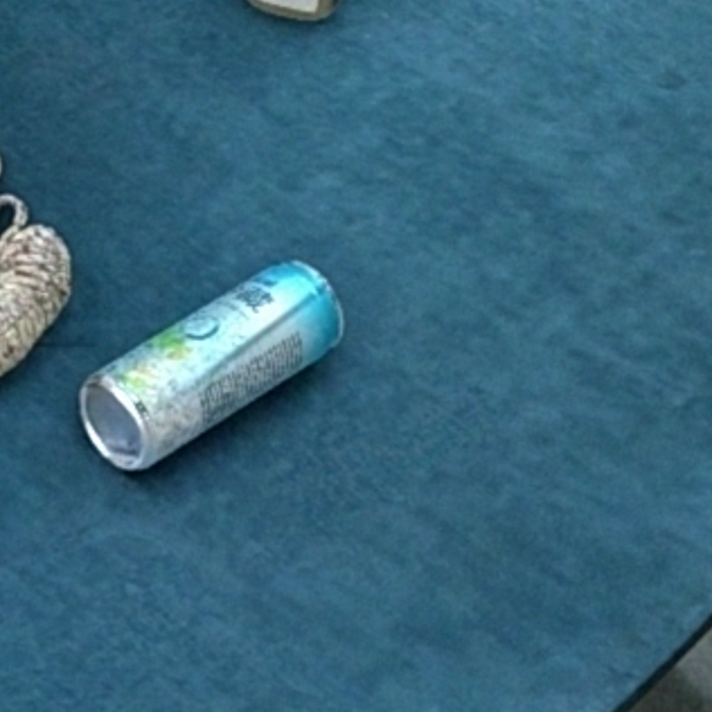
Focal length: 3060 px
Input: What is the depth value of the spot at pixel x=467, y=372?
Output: 5.6ft
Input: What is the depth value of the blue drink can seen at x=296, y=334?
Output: 5.4ft
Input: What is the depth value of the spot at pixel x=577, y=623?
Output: 5.3ft
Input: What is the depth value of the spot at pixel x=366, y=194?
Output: 5.9ft
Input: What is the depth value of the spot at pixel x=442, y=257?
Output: 5.8ft
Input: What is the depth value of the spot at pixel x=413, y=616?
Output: 5.2ft
